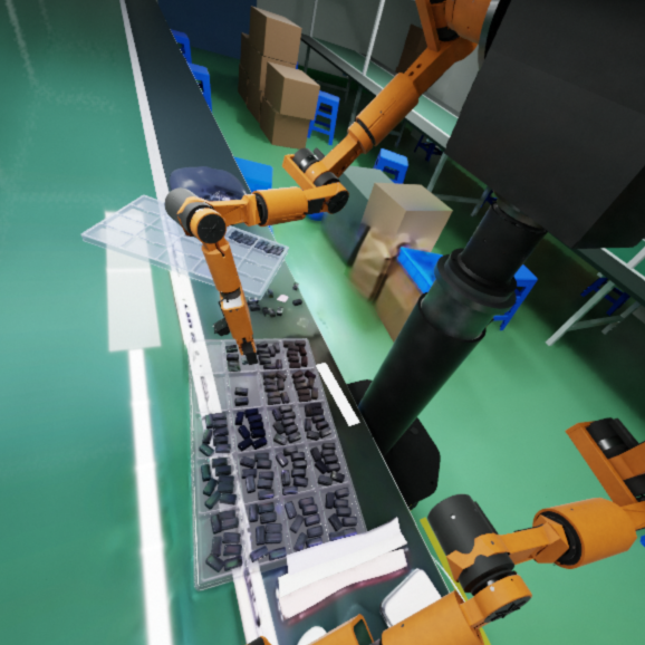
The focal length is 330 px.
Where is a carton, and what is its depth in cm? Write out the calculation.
Position in the image: (386, 234)
Endpoints: (362, 297), (419, 185)
Apparent size = sqrt((419 - 362)**2 + (297 - 185)**2) = 126 px
Physical size ~ 79.3 cm
Distance from the camera = focal length * physical size / apparent size = 330 * 79.3 / 126 = 207.7 cm
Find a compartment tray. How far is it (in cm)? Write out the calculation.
Position in the image: (295, 498)
Endpoints: (191, 465), (345, 461)
Apparent size = sqrt((345 - 191)**2 + (465 - 461)**2) = 154 px
Physical size ~ 29.6 cm
Distance from the camera = focal length * physical size / apparent size = 330 * 29.6 / 154 = 63.4 cm
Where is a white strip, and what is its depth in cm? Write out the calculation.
Position in the image: (360, 544)
Endpoints: (287, 565), (399, 526)
Apparent size = sqrt((399 - 287)**2 + (565 - 526)**2) = 119 px
Physical size ~ 21.7 cm
Distance from the camera = focal length * physical size / apparent size = 330 * 21.7 / 119 = 60.2 cm
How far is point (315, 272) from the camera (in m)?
2.373
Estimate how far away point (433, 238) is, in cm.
216.6
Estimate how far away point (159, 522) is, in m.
0.544
